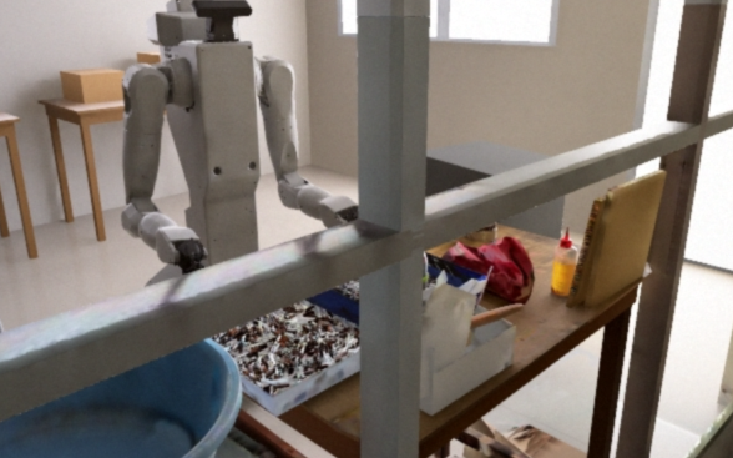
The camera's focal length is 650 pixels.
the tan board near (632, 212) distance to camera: 1.29 m
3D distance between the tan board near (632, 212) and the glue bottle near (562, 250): 0.15 m
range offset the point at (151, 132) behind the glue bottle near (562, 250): 0.69 m
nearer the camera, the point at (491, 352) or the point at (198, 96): The point at (491, 352)
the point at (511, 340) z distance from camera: 1.08 m
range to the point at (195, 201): 2.21 m
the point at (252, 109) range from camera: 2.07 m
